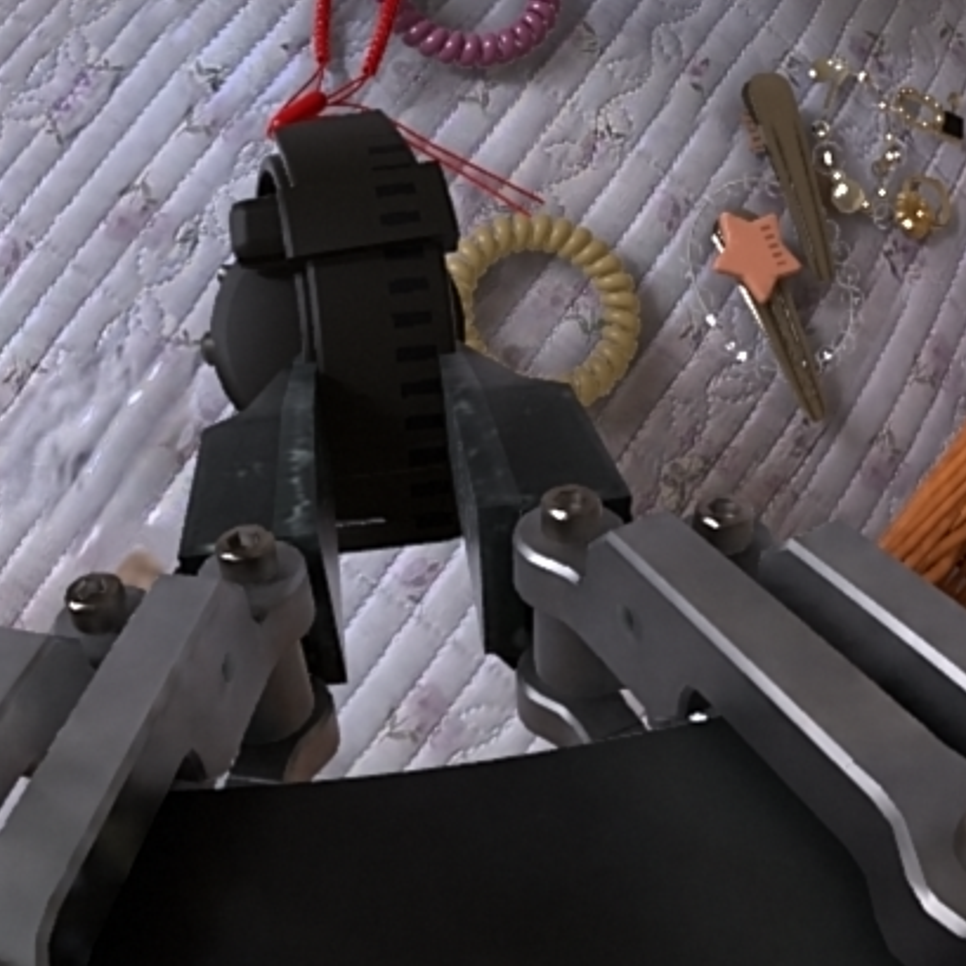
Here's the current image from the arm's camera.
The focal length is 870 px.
In the direction the fingers point, how far is the metallic hair clip at (778, 131) ahead of the jaws? Answer in centimeters. Round it. Number only.
10
Quick one: lateral offset from the jaws to the cream coil hair tie at (490, 249)? Answer in centimeters. Round it. Number only. Count right as positive.
+4
From the wrist camera, does the red cord bracelet at (310, 112) show up left or right of the gripper?
left
For alignment with the metallic hair clip at (778, 131), how should the TCP move sideways and vertically in the tool frame? Answer in centimeters. Round it. Number only. Count right and up as positive.
(+12, +3)
how far is the red cord bracelet at (310, 112) off the gripper line vertically in the hand cam
Answer in centimeters. Round it. Number only. Positive means up.
+3
Teleop check — nudging the hand 25 cm forward, would it still be short of the red cord bracelet at (310, 112)? True or false?
False
How far is the cream coil hair tie at (490, 249) beyond where the jaws currently end, along the gripper axis? Answer in centimeters. Round it. Number only.
8
